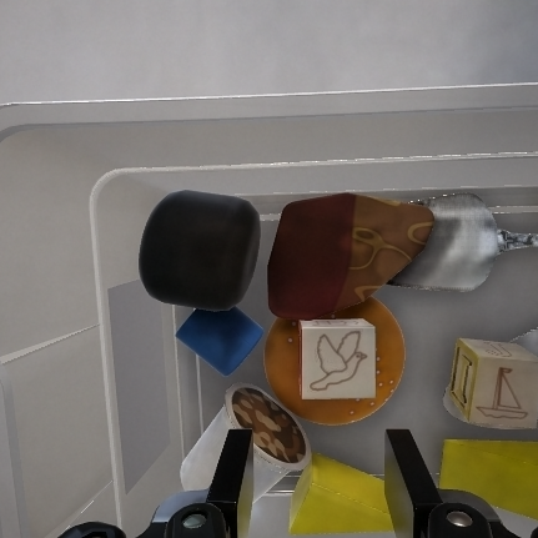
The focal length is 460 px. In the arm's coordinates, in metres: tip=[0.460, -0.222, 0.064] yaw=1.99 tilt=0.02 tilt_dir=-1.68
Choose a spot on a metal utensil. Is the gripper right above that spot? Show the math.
Metal utensil: at (458, 262)
Going straight down, the gripper lands at: (316, 394)
Error right in the image: about 0.069 m
Error up in the image: about 0.049 m
Image right, in the arm's axes = (cos(yaw), sin(yaw)) = (cos(1.99), sin(1.99)) = (-0.407, 0.913)
Image up, in the arm's axes = (-sin(yaw), cos(yaw)) = (-0.913, -0.407)
Move = error right * image right + error up * image up = 0.069 * (-0.407, 0.913) + 0.049 * (-0.913, -0.407) = (-0.073, 0.043) m
New position = tip + move = (0.460, -0.222) + (-0.073, 0.043) = (0.387, -0.179) m
Distance to move = sqrt((-0.073)^2 + 0.043^2) = 0.085 m
Lined up (within 0.02 m)? 0.085 >= 0.02, so no
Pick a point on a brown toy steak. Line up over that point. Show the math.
Brown toy steak: at (320, 251)
Going straight down, the gripper lands at: (316, 394)
Error right in the image: about 0.002 m
Error up in the image: about 0.055 m
Image right, in the arm's axes = (cos(yaw), sin(yaw)) = (cos(1.99), sin(1.99)) = (-0.407, 0.913)
Image up, in the arm's axes = (-sin(yaw), cos(yaw)) = (-0.913, -0.407)
Move = error right * image right + error up * image up = 0.002 * (-0.407, 0.913) + 0.055 * (-0.913, -0.407) = (-0.051, -0.021) m
New position = tip + move = (0.460, -0.222) + (-0.051, -0.021) = (0.409, -0.243) m
Distance to move = sqrt((-0.051)^2 + (-0.021)^2) = 0.055 m
Already lined up (within 0.02 m)? 0.055 >= 0.02, so no
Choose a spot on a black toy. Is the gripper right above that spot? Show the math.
Black toy: at (206, 265)
Going straight down, the gripper lands at: (316, 394)
Error right in the image: about -0.043 m
Error up in the image: about 0.053 m
Image right, in the arm's axes = (cos(yaw), sin(yaw)) = (cos(1.99), sin(1.99)) = (-0.407, 0.913)
Image up, in the arm's axes = (-sin(yaw), cos(yaw)) = (-0.913, -0.407)
Move = error right * image right + error up * image up = -0.043 * (-0.407, 0.913) + 0.053 * (-0.913, -0.407) = (-0.031, -0.061) m
New position = tip + move = (0.460, -0.222) + (-0.031, -0.061) = (0.429, -0.283) m
Distance to move = sqrt((-0.031)^2 + (-0.061)^2) = 0.068 m
Lined up (within 0.02 m)? 0.068 >= 0.02, so no
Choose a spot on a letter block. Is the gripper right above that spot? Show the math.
Letter block: at (486, 397)
Going straight down, the gripper lands at: (316, 394)
Error right in the image: about 0.074 m
Error up in the image: about -0.007 m
Image right, in the arm's axes = (cos(yaw), sin(yaw)) = (cos(1.99), sin(1.99)) = (-0.407, 0.913)
Image up, in the arm's axes = (-sin(yaw), cos(yaw)) = (-0.913, -0.407)
Move = error right * image right + error up * image up = 0.074 * (-0.407, 0.913) + (-0.007) * (-0.913, -0.407) = (-0.024, 0.070) m
New position = tip + move = (0.460, -0.222) + (-0.024, 0.070) = (0.436, -0.152) m
Distance to move = sqrt((-0.024)^2 + 0.070^2) = 0.074 m
Lined up (within 0.02 m)? 0.074 >= 0.02, so no
